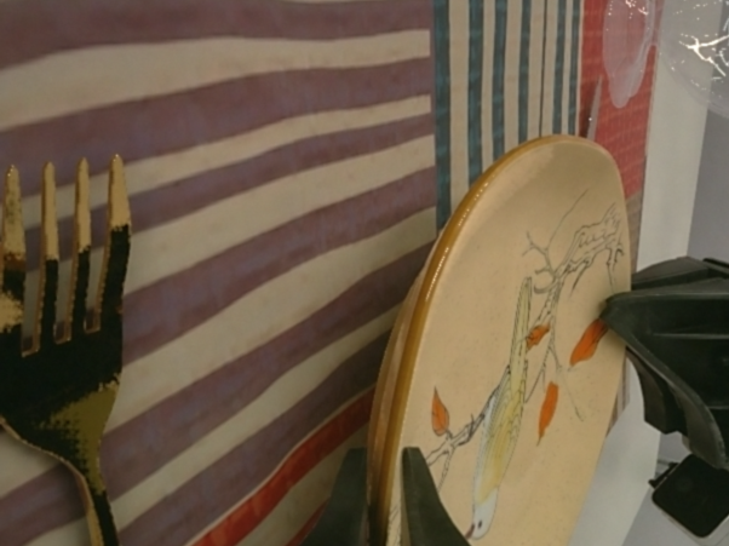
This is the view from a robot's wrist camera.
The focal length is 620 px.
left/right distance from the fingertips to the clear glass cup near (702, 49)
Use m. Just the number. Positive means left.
-0.163
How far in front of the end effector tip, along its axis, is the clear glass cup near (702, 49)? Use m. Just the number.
0.197
